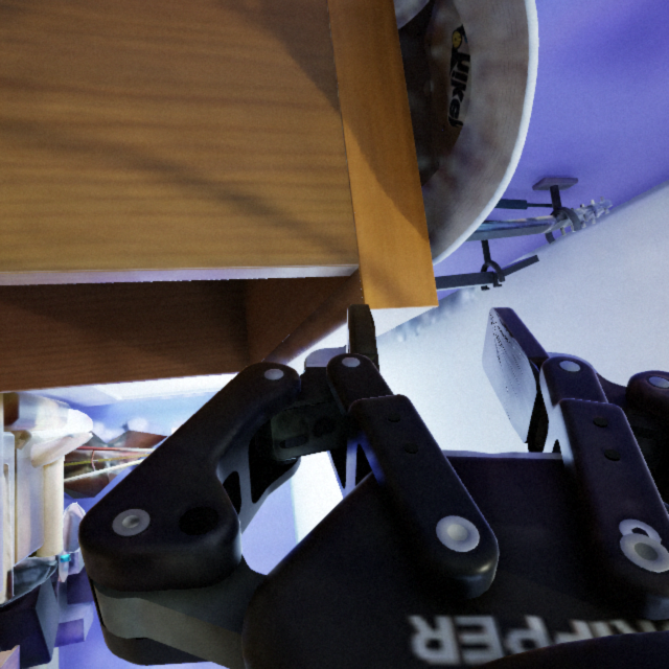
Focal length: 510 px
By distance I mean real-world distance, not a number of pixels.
> Kindly provide the distance between the point at (415, 529) and the point at (635, 207).
1488 millimetres.
> For this image, is the camera closer to the point at (49, 146) or not, when compared with the point at (635, 207)? Return a boolean.
True
> Checking: how far is the point at (202, 100) from my camera right now?
200 millimetres.
